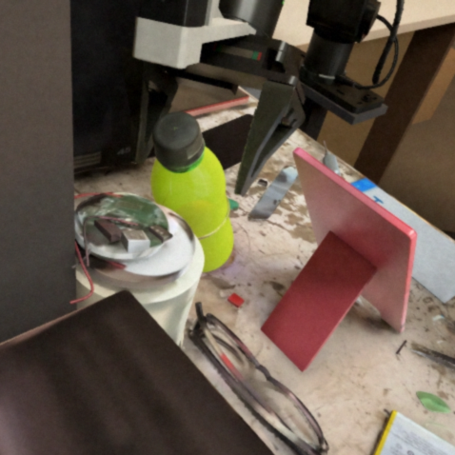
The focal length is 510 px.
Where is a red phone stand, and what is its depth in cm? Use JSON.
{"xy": [371, 260], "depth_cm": 35.2}
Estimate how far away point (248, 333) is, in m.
0.427
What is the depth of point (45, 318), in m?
0.323
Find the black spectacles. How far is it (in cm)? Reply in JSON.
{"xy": [306, 447], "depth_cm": 34.6}
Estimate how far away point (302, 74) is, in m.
0.762
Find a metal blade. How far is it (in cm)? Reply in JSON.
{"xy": [283, 184], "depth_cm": 58.7}
